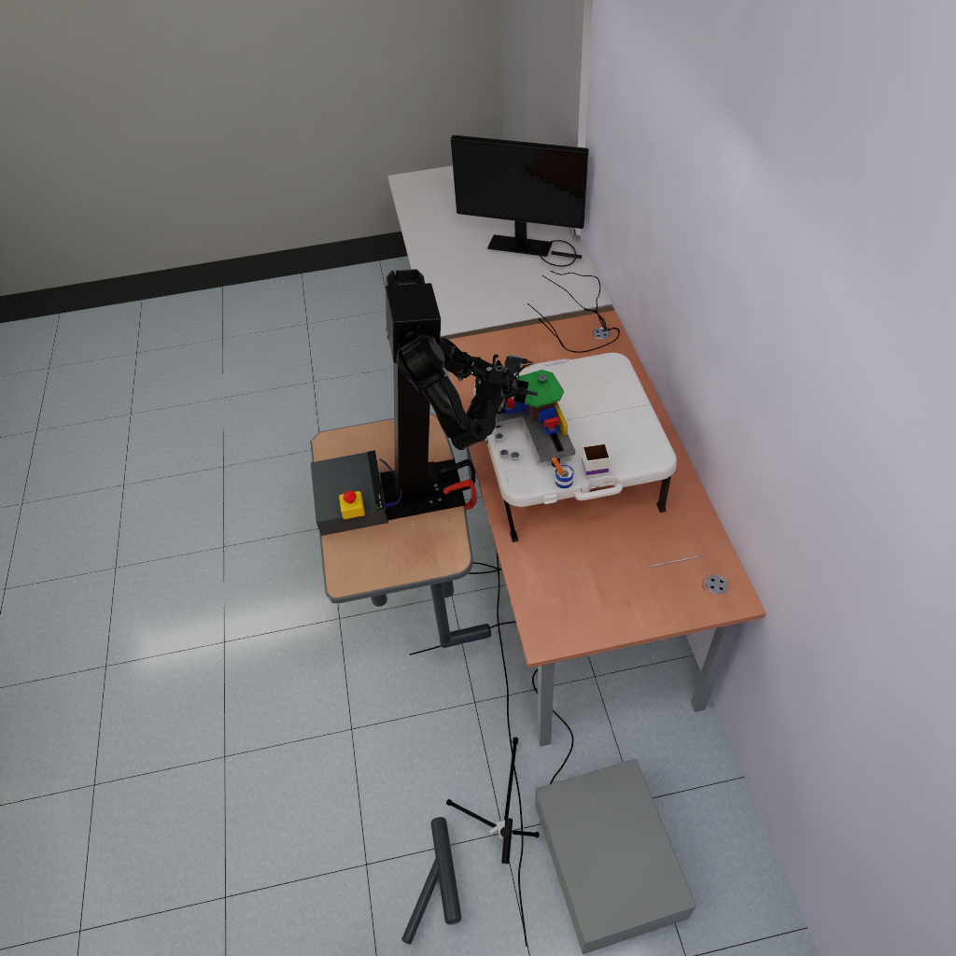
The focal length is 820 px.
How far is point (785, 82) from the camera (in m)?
1.69
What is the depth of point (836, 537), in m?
1.84
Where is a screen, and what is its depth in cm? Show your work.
Location: (497, 193)
Endpoints: (454, 191), (586, 204)
Apparent span = √((586 - 454)² + (204 - 191)²) = 133 px
Physical span ≈ 54.1 cm
Distance = focal length × physical span / apparent span = 820 × 54.1 / 133 = 333.5 cm
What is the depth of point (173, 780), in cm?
281.2
